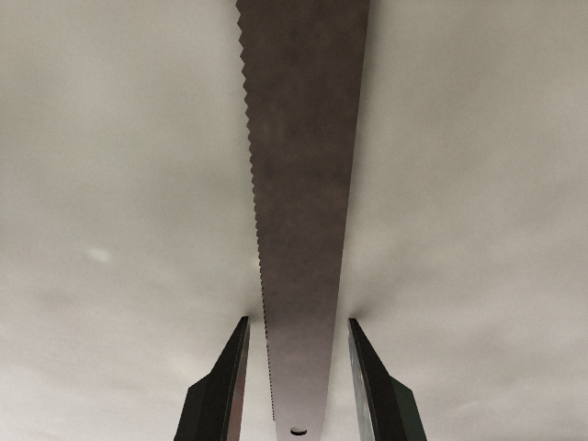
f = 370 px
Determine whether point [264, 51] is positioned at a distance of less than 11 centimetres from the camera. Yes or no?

Yes.

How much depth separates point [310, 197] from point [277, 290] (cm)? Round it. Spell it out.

Two centimetres.

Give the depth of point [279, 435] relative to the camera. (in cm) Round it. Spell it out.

Nineteen centimetres.

